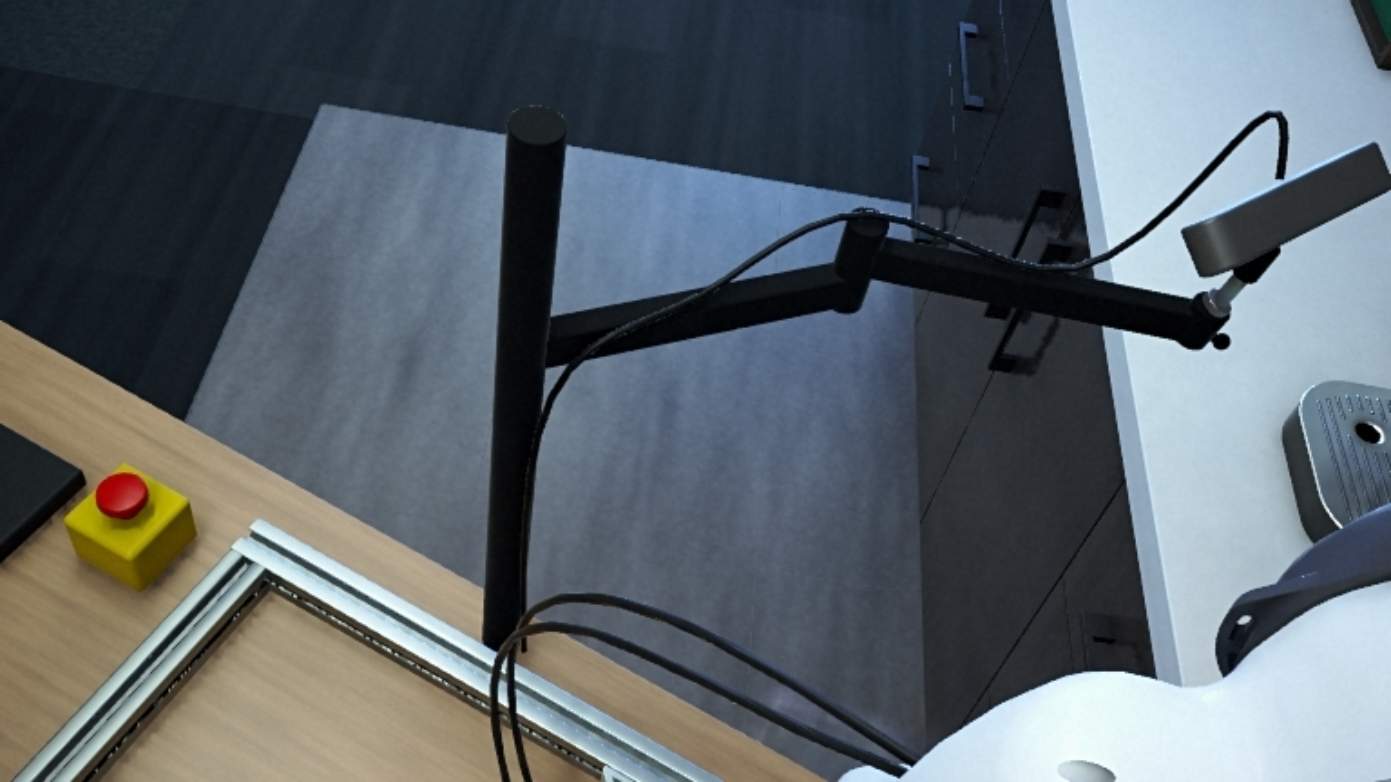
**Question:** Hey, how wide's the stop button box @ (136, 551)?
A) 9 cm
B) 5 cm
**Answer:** A

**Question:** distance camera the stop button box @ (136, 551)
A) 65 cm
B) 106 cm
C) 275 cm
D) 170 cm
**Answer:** B

